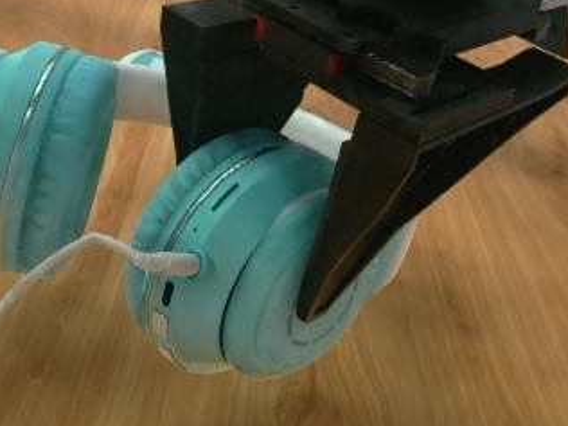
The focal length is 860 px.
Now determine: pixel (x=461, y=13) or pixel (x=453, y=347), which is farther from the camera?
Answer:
Pixel (x=453, y=347), I'd say.
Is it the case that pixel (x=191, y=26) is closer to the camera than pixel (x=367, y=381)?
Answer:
Yes.
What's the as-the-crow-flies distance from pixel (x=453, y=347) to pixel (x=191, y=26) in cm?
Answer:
Straight line: 21.1cm.
